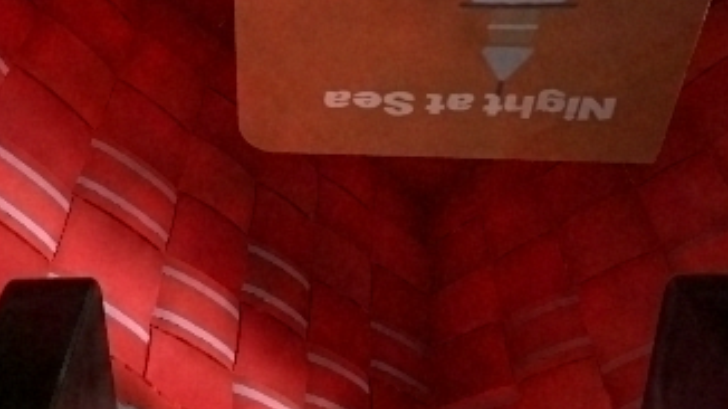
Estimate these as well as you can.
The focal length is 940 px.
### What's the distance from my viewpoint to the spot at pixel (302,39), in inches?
5.6 inches

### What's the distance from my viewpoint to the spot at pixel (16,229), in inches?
4.9 inches

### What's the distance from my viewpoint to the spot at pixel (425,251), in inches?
8.3 inches

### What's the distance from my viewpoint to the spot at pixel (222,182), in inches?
6.6 inches

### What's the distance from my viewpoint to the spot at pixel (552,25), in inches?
5.6 inches

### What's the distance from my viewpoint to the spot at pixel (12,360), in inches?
2.5 inches

